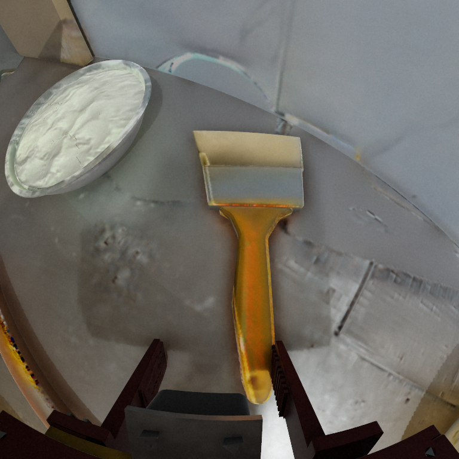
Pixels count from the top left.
Q1. For a student exercise: find the displacement, in the gripper frame, from the fingertips to the flour bowl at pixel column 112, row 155.
A1. 3.0 inches left, then 5.0 inches up, then 1.5 inches forward.

